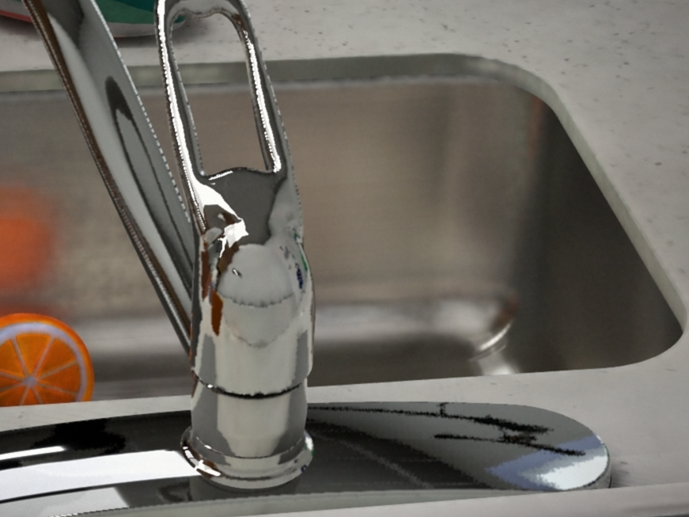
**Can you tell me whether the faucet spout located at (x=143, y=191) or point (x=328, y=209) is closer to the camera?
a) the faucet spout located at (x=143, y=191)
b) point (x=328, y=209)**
a

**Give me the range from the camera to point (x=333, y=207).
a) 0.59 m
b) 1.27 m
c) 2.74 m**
b

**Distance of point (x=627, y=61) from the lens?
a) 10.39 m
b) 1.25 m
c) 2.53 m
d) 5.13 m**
b

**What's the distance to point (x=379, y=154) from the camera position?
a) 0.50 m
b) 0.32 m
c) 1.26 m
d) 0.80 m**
c

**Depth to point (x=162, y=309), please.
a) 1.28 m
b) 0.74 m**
a

